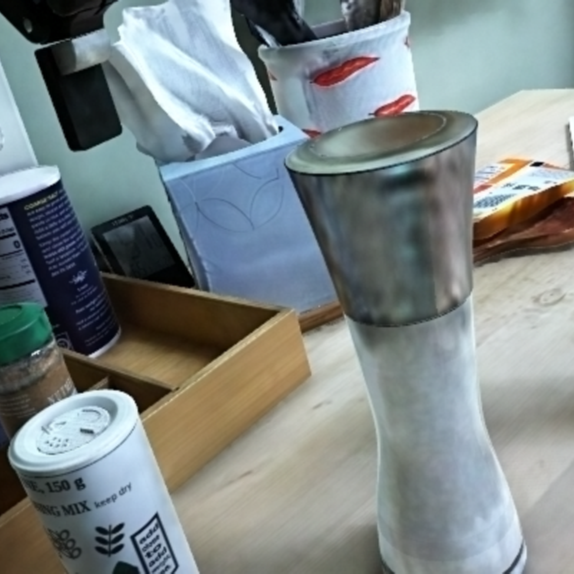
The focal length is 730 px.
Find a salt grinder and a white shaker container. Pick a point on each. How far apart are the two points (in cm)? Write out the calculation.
Salt grinder: at (419, 494), depth ≈ 28.1 cm
White shaker container: at (129, 528), depth ≈ 27.5 cm
Gap across the image ≈ 11.1 cm
Depth gap = 28.1 - 27.5 = 0.6 cm
Straight-line distance = sqrt(gap across the image^2 + depth gap^2) = sqrt(11.1^2 + 0.6^2) = 11.1 cm
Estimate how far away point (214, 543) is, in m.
0.362
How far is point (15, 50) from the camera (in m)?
0.582
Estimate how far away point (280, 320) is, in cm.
45.0
